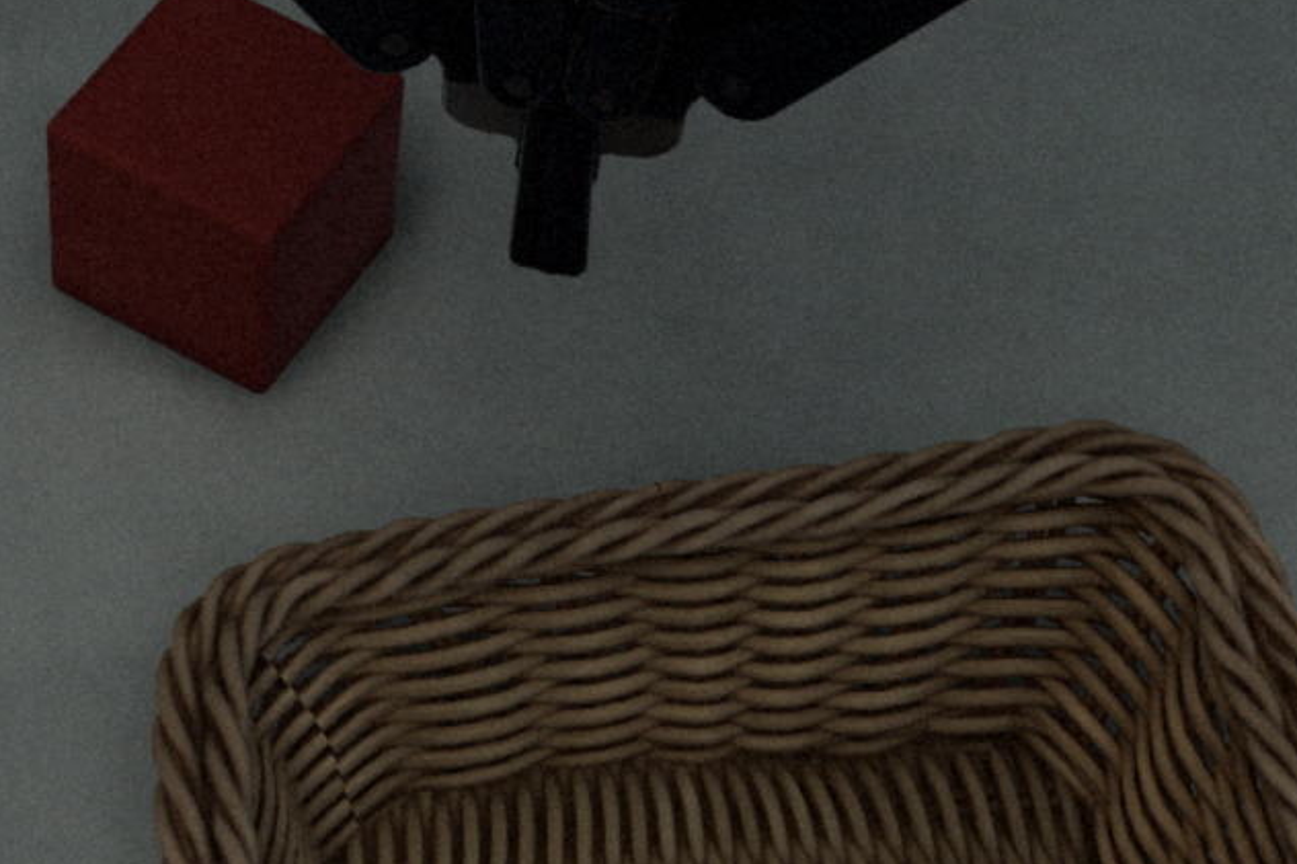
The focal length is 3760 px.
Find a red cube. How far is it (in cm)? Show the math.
Location: (220, 105)
Opposite edges: (139, 333), (301, 23)
Size in pixels = √((301 - 139)² + (333 - 23)²) = 350 px
True size ≈ 6.8 cm
Depth = focal length × true size / size in pixels = 3760 × 6.8 / 350 = 73.1 cm
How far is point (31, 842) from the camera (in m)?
0.666
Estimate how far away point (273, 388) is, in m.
0.731
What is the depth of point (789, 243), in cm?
76.5
